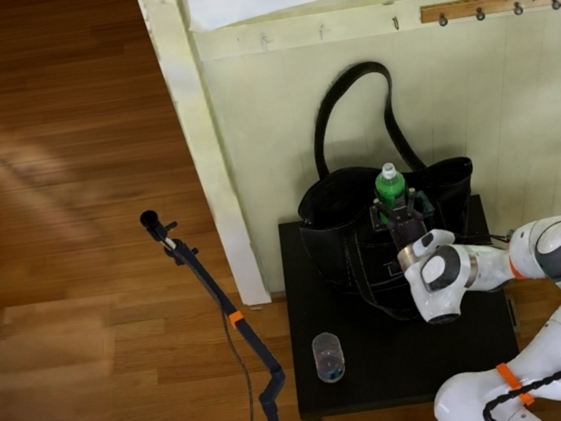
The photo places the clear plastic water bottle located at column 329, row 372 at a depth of 2.33 metres.
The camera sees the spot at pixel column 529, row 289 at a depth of 2.99 metres.
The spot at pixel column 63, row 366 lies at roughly 3.04 metres from the camera.
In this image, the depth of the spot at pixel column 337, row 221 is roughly 2.57 metres.
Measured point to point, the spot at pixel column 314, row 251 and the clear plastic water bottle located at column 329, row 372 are 0.31 metres apart.
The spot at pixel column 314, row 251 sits 2.46 metres from the camera.
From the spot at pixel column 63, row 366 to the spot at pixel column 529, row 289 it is 1.44 metres.
